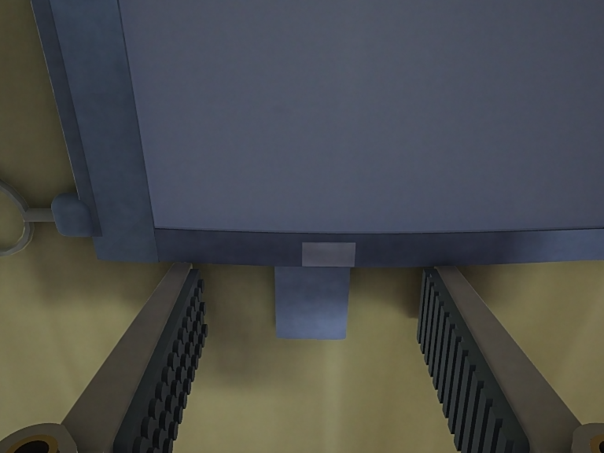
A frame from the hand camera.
Q1. what depth is the surface at column 151, row 213 at
Answer in a sentence.
A1. It's about 0.113 meters away.

Q2. What's the straight distance from the surface at column 330, row 253 over to the surface at column 573, row 443? Tell me briefly.
A2. Straight line: 0.063 meters.

Q3. The surface at column 85, row 381 — depth? Answer in a sentence.
A3. It's about 0.147 meters away.

